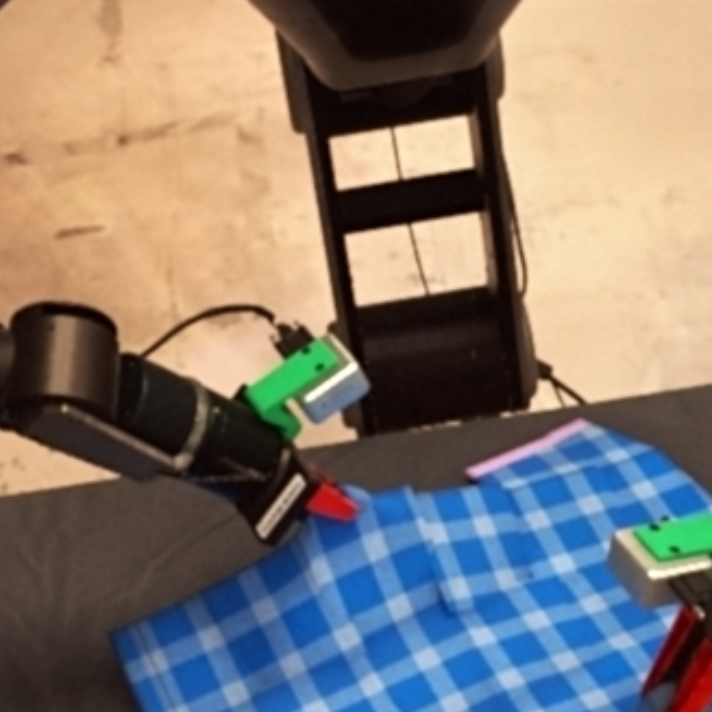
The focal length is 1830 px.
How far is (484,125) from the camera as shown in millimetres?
1566

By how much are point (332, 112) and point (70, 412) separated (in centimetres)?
62.6

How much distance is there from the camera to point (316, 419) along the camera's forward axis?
1.095 m

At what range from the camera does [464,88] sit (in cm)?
155.1

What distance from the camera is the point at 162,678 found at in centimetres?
117.1

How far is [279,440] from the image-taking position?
1.099m

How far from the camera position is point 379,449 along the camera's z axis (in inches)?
53.94

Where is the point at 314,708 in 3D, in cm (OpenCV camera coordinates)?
(-2.6, 22.4, 115.6)

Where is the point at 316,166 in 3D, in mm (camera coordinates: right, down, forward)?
(-34, -162, 1570)

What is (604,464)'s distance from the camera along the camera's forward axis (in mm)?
1299

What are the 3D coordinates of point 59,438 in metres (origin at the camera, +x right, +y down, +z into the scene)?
(-0.164, 0.046, 1.012)

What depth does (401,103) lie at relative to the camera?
155.0 centimetres

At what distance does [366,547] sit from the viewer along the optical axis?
3.887 feet
